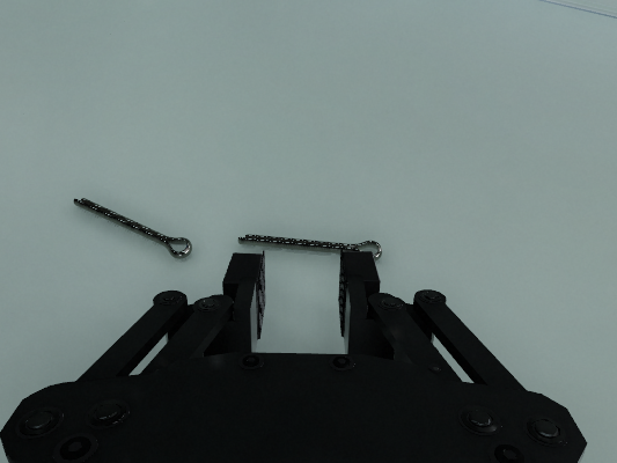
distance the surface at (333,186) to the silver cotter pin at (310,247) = 3.2 cm
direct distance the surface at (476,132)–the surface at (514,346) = 9.9 cm
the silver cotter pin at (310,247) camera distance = 19.7 cm
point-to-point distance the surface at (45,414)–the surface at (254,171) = 14.8 cm
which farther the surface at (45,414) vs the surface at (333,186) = The surface at (333,186)
